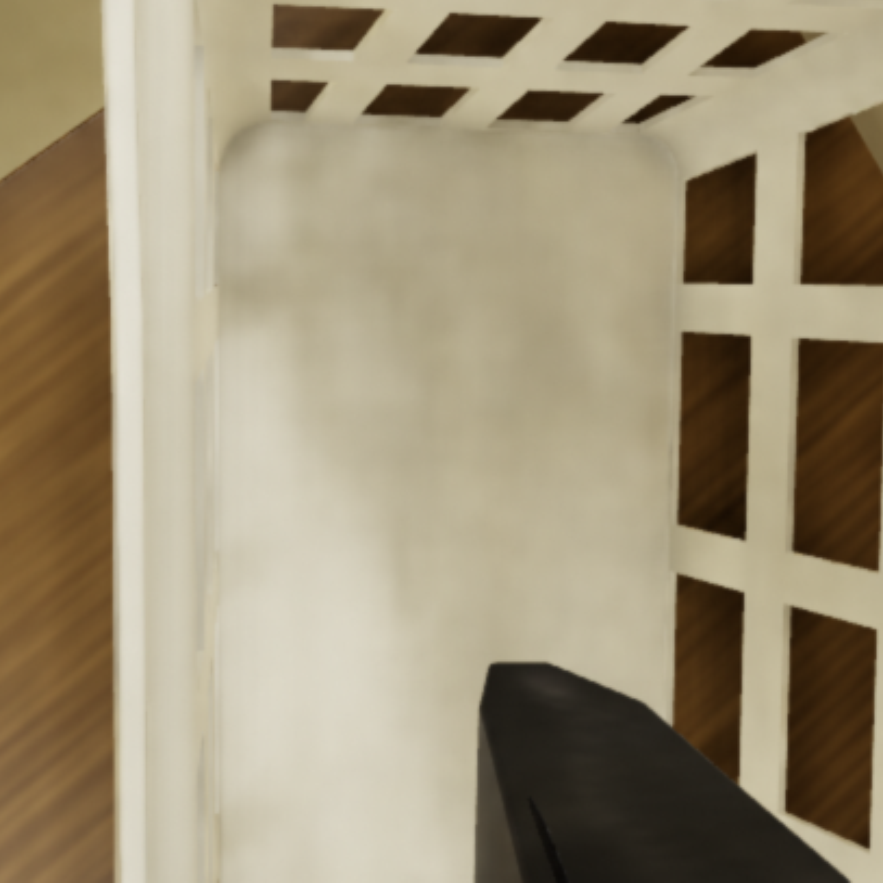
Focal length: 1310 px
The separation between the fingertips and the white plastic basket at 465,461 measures 71 mm.
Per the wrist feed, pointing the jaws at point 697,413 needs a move up.
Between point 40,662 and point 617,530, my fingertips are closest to point 40,662.
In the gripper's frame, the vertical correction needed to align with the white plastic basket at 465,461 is 10 mm up.
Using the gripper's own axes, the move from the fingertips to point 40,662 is 23 mm left, 10 mm down and 50 mm forward.
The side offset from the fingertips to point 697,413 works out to 60 mm right.
